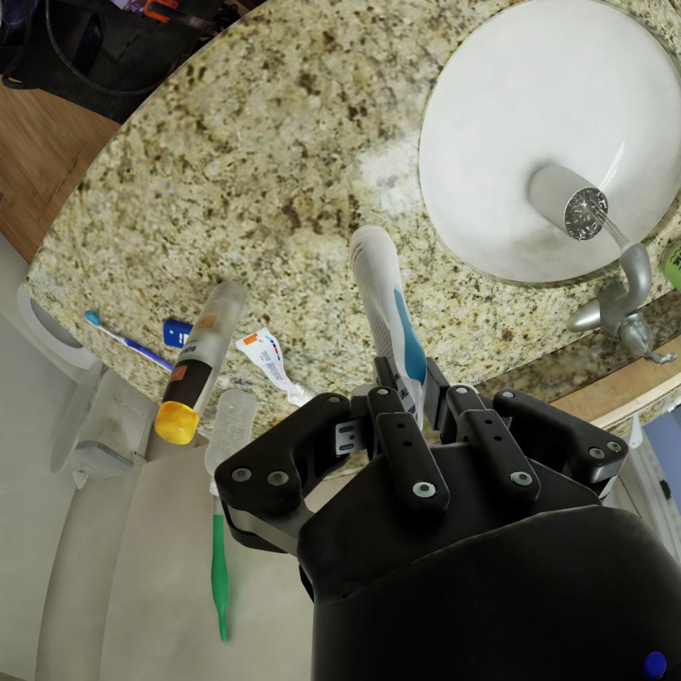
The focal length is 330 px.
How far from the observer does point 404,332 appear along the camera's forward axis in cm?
15.1

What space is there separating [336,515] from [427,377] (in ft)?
0.307

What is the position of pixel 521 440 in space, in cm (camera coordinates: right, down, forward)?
(7.4, 4.1, 12.0)

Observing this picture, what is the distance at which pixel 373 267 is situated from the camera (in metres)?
0.203

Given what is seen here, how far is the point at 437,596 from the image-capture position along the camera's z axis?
1.26 inches

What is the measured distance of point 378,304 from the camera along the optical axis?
179mm

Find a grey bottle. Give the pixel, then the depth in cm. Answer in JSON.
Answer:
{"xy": [204, 346], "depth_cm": 27.7}

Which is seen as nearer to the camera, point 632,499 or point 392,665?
point 392,665

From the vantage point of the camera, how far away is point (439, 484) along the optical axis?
70 millimetres

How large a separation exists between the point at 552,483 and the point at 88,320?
518mm

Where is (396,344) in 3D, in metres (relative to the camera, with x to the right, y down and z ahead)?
(0.024, 0.002, 0.142)

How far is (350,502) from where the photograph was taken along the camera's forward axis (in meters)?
0.074

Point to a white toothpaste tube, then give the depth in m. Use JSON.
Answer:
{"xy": [270, 363], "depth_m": 0.438}

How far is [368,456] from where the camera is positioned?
0.122 m

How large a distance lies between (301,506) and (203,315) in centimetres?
27.4

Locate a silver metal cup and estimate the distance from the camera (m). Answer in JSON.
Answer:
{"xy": [562, 199], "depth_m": 0.329}

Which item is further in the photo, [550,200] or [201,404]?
[550,200]

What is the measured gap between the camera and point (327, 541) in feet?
0.206

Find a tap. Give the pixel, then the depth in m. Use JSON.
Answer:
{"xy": [599, 309], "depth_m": 0.369}

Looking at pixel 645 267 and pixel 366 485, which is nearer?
pixel 366 485

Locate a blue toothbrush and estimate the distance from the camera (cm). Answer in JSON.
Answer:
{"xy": [125, 340], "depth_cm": 40.9}

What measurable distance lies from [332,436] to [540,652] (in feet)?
0.331
